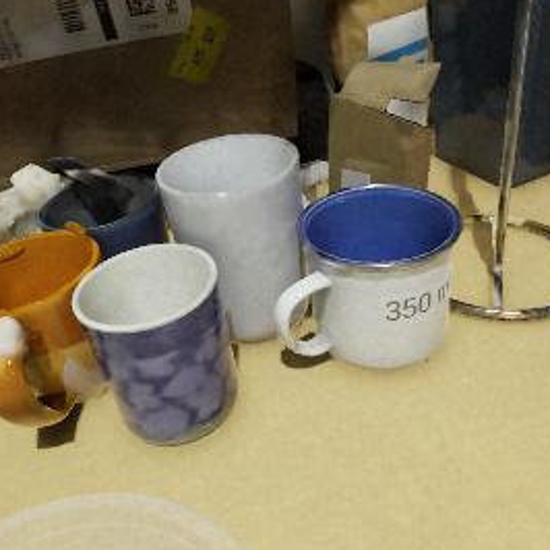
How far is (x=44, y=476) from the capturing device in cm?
31.5

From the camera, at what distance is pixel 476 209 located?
0.495 metres

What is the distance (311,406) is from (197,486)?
0.081m

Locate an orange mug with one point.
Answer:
(32,342)

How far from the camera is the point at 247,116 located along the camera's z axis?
0.436 meters

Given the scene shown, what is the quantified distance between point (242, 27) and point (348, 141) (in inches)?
4.54

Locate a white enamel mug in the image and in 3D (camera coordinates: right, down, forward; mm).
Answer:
(371,247), at (70, -20, 393)

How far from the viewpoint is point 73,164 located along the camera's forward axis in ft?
1.329

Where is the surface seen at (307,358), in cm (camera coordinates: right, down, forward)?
(2.2, 5.6, 36.6)

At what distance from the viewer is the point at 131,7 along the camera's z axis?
0.369 meters

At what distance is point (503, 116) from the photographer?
477 mm

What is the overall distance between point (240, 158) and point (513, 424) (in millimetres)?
243

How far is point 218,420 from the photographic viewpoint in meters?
0.322

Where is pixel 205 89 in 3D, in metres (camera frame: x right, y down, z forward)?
(-0.053, -0.141, 0.415)

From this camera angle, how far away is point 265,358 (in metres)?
0.371
